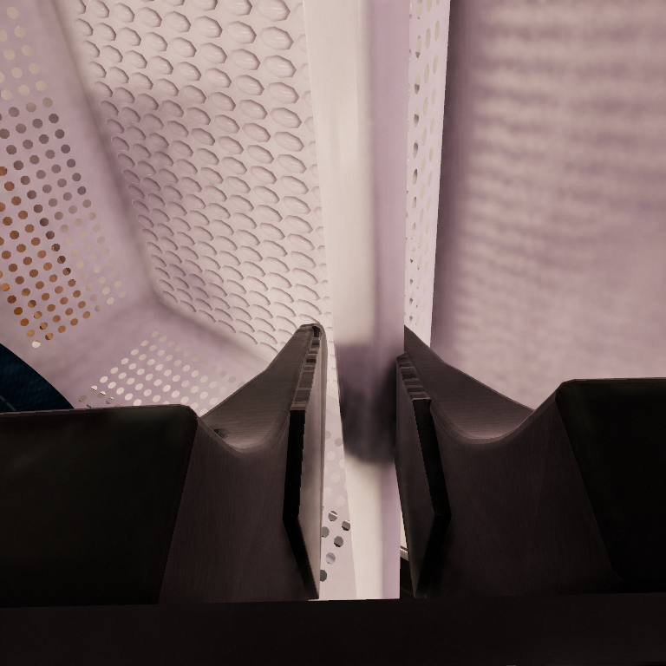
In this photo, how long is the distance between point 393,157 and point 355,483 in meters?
0.086

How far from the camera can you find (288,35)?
0.630ft

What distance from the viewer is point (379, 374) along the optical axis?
11.6 cm

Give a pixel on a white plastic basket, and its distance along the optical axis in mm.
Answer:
(303,170), 223 mm

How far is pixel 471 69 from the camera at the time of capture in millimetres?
162

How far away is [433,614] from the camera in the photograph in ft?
0.094

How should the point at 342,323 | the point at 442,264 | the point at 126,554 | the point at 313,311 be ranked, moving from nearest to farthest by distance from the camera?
the point at 126,554 → the point at 342,323 → the point at 442,264 → the point at 313,311

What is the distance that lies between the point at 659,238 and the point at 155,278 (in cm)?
28.2

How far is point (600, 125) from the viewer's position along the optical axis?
149 millimetres

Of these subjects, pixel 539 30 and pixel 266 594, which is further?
pixel 539 30

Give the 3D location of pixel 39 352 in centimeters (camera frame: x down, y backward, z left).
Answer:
(1.1, -34.5, 17.2)

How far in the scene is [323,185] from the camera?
0.093 meters

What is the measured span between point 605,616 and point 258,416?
0.063 meters

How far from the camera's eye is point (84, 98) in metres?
0.288

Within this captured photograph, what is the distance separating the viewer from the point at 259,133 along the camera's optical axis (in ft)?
0.741

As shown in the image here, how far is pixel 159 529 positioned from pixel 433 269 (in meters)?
0.175

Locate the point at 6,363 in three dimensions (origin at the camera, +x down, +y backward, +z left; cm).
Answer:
(1.4, -26.8, 14.9)
